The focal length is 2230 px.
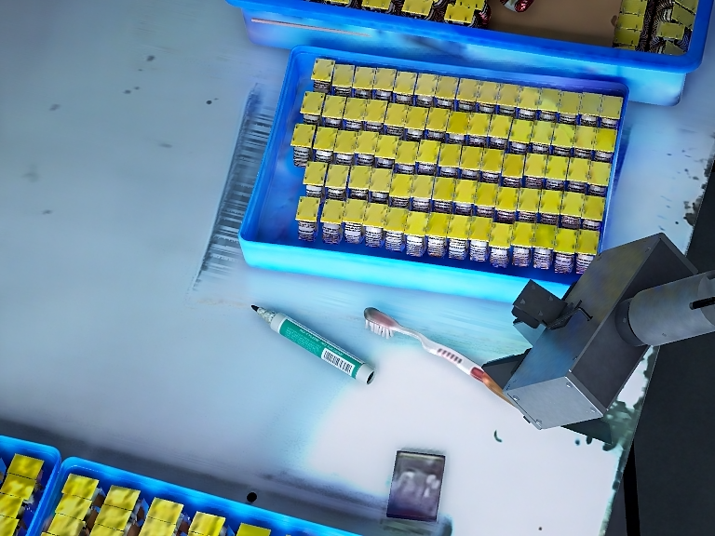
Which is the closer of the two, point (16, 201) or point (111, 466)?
point (111, 466)

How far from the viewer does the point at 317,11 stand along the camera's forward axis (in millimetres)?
1996

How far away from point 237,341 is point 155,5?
0.398 meters

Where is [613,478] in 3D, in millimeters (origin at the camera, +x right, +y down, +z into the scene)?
(205, 169, 1790)

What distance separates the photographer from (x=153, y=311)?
1.908m

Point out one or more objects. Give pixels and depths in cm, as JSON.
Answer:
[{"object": "toroid", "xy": [586, 100], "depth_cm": 197.1}]

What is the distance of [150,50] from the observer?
2.081 metres

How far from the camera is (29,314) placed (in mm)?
1912

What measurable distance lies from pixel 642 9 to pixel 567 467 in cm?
46.9

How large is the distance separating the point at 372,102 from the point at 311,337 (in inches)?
9.54

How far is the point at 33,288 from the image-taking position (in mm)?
1928

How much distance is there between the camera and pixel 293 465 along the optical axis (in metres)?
1.811

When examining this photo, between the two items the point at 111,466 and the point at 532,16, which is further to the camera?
the point at 532,16

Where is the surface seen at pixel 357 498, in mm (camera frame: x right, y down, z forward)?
(0, 185, 1791)

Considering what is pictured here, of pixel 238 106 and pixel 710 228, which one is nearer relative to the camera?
pixel 238 106

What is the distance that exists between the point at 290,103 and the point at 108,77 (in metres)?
0.178

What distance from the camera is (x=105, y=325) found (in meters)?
1.901

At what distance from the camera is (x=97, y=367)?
187.7cm
